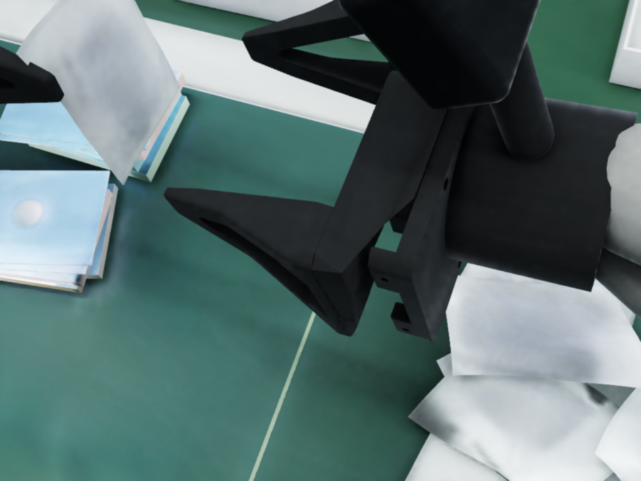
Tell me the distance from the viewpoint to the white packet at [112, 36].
~27.8 centimeters
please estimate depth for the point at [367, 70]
~29.2 centimeters
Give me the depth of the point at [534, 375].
~34.7 centimeters
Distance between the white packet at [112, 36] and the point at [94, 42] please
~1.0 centimeters
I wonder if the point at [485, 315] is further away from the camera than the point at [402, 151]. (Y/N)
Y
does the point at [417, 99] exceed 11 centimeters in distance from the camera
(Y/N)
Y
